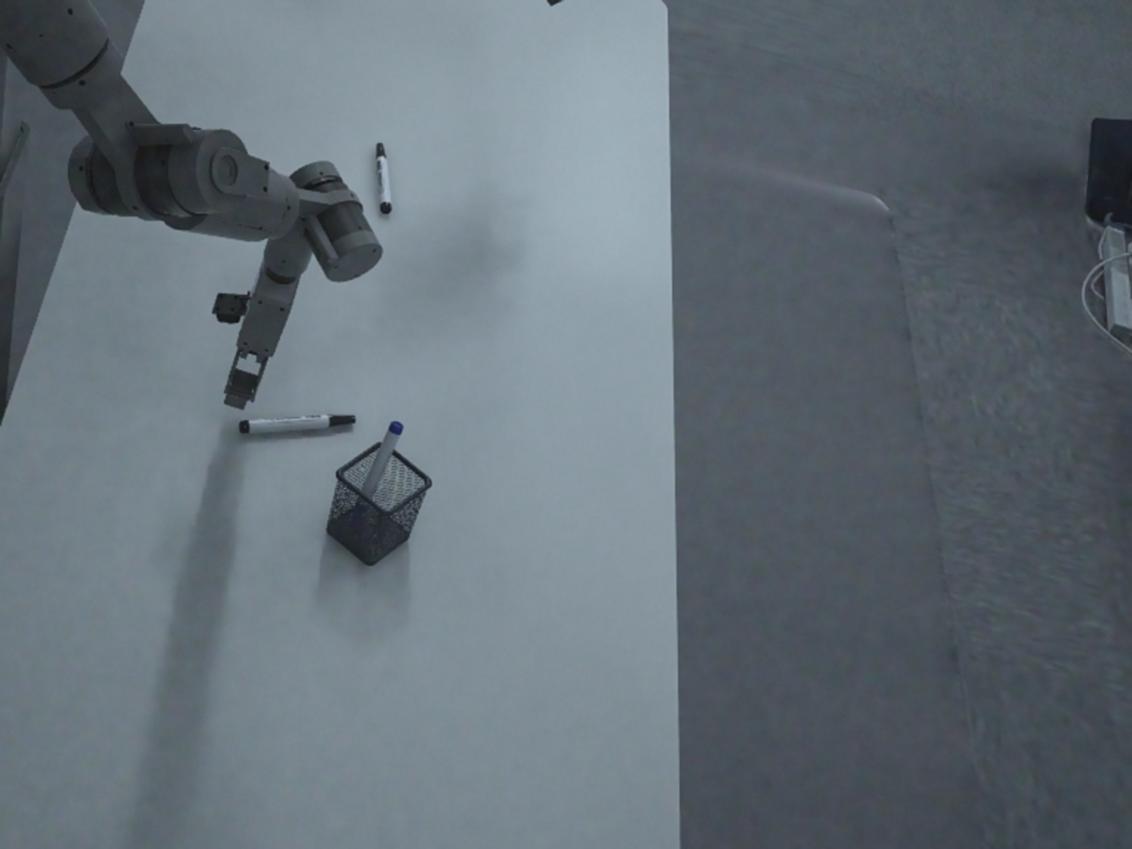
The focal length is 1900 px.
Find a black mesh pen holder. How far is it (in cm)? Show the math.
Pixel: (385, 531)
Edge pixels: (340, 545), (408, 460)
Size in pixels = sqrt((408 - 340)^2 + (545 - 460)^2) = 109 px
True size: about 11.9 cm
Distance = focal length * true size / size in pixels = 1900 * 11.9 / 109 = 207.4 cm
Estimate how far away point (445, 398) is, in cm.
224.9
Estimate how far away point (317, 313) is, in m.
2.290
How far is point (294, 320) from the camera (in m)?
2.270
